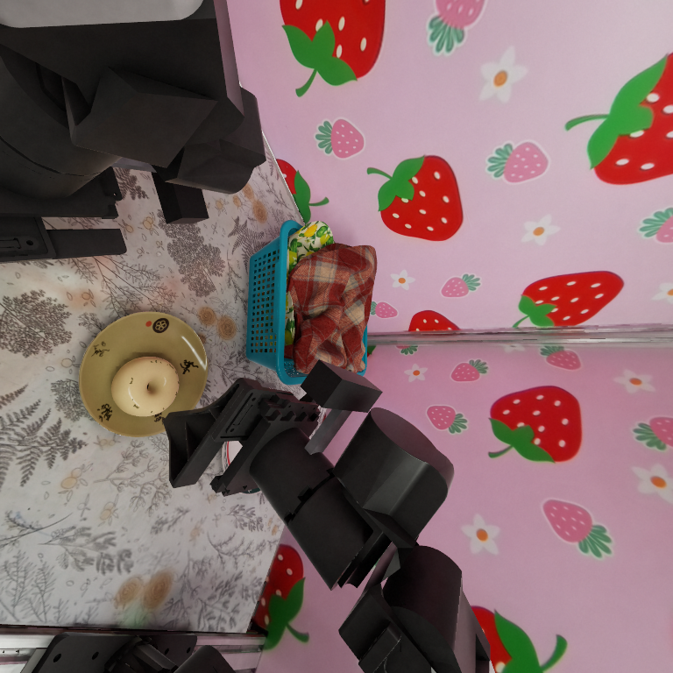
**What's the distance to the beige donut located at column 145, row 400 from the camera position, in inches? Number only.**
13

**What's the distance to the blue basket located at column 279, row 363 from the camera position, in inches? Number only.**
17

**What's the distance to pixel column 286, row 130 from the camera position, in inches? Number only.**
23

